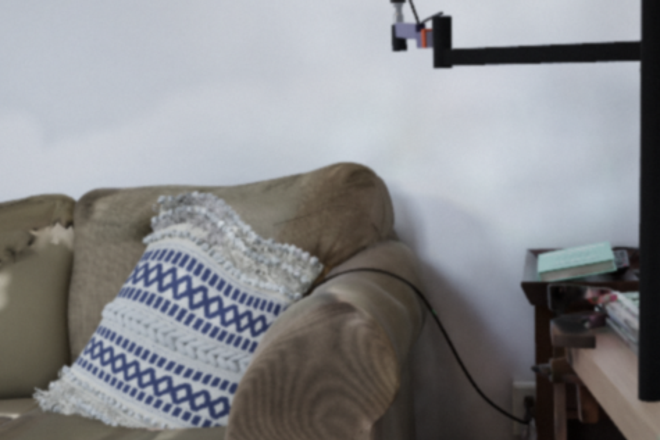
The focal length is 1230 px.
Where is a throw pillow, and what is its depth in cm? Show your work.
Pixel: (203, 306)
Opposite edges: (120, 424), (247, 225)
Apparent size = sqrt((247 - 120)^2 + (424 - 225)^2) = 236 px
Real size ≈ 46.6 cm
Depth = focal length * real size / apparent size = 1230 * 46.6 / 236 = 242.9 cm
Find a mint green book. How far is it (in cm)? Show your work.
Pixel: (550, 268)
Opposite edges: (537, 269), (613, 255)
Apparent size = sqrt((613 - 537)^2 + (269 - 255)^2) = 77 px
Real size ≈ 15.9 cm
Depth = focal length * real size / apparent size = 1230 * 15.9 / 77 = 254.0 cm
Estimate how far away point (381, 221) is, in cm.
264.1
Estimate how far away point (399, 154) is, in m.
2.828
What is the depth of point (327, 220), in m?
2.546
